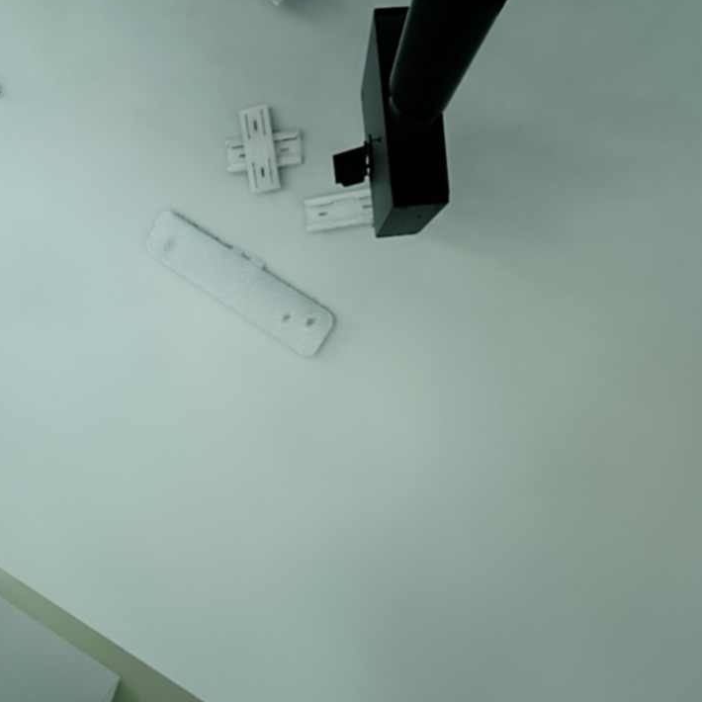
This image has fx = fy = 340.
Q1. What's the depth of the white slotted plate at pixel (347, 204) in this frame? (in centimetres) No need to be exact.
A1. 45 cm from the camera.

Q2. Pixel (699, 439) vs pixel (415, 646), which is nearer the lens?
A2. The nearer one is pixel (699, 439).

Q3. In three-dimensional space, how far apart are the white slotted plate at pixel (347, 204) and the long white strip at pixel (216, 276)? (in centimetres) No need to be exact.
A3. About 21 cm.

